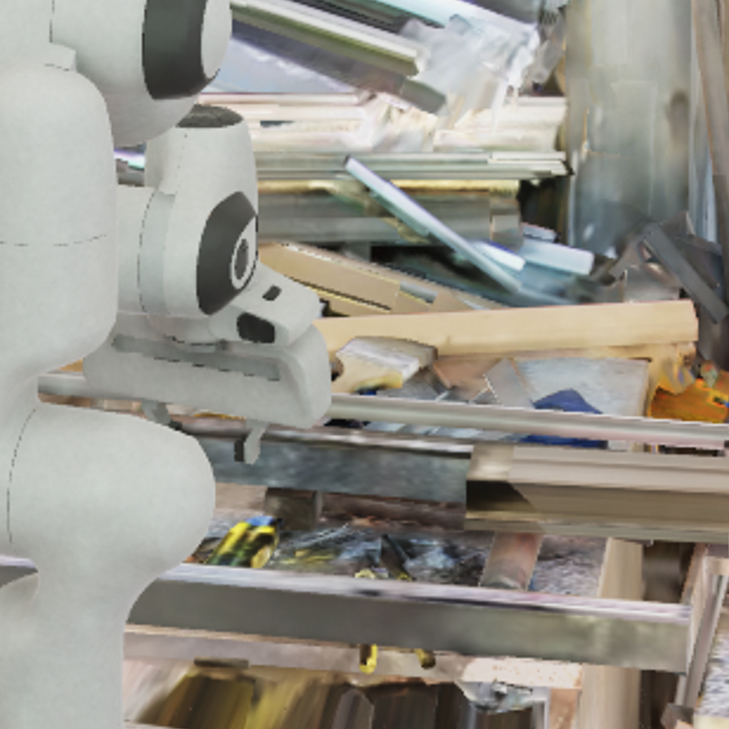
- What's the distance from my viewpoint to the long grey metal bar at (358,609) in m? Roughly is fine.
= 4.3
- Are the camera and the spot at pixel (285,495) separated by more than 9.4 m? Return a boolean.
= false
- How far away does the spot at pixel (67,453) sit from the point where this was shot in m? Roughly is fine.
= 3.8
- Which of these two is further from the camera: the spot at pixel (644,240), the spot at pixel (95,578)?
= spot at pixel (644,240)
